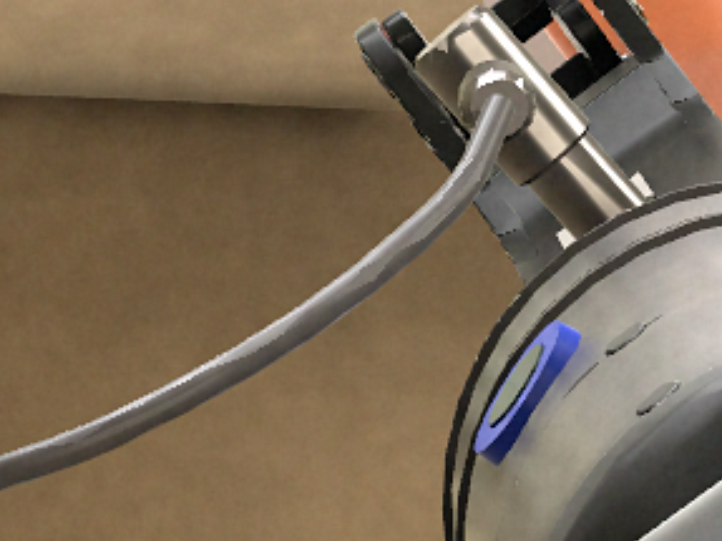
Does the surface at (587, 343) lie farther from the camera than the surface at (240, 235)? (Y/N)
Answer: N
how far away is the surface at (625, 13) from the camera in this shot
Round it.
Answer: 58 cm
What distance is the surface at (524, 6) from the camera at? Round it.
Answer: 60 cm
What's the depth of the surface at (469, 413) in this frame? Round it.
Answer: 51 cm
